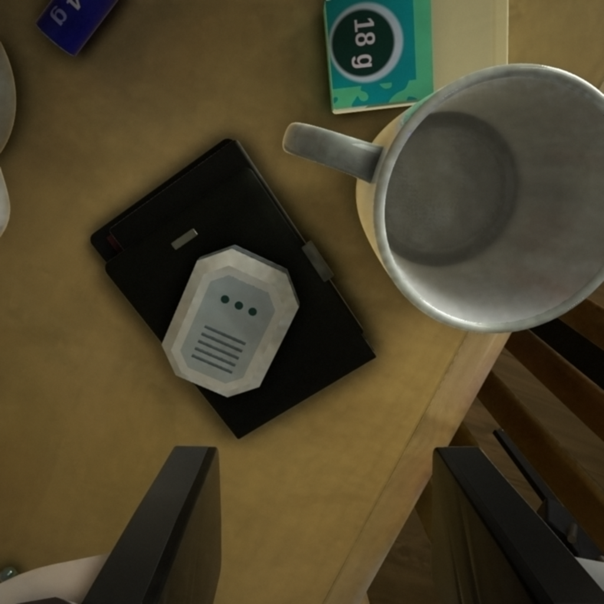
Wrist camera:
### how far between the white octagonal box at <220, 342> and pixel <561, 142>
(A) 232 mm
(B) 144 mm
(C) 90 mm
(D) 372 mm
B

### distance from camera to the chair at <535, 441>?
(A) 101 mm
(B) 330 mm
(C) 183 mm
B

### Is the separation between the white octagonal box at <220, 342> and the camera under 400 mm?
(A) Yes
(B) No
A

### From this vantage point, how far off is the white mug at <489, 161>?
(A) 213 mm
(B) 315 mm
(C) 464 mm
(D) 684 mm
A

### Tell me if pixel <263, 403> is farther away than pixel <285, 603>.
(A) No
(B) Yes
A

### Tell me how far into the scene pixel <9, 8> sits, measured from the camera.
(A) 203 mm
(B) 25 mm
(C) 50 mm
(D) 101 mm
A

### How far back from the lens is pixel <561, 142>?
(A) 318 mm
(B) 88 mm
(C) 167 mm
C

